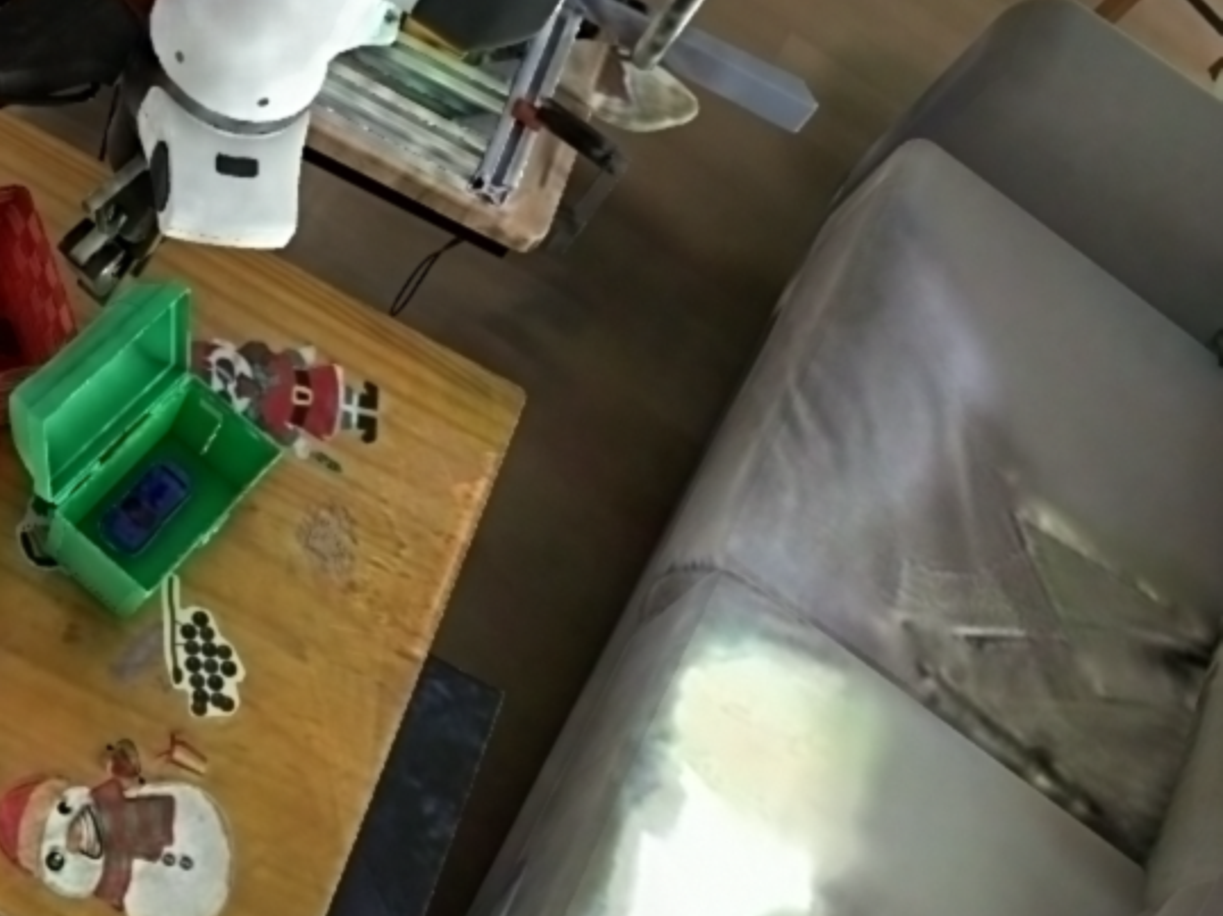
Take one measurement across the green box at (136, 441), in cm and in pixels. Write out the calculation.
Real size ≈ 14.9 cm
Edge pixels: (57, 352), (215, 530)
Size in the image = √((215 − 57)² + (530 − 352)²) = 238 px
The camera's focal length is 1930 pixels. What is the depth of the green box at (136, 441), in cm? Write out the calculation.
Distance from the camera = focal length × real size / size in the image = 1930 × 14.9 / 238 = 120.8 cm
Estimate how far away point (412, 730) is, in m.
1.828
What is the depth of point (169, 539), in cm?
123.0
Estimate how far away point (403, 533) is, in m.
1.293
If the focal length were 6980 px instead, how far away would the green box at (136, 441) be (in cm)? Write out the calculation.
Distance from the camera = focal length × real size / size in the image = 6980 × 14.9 / 238 = 437.0 cm
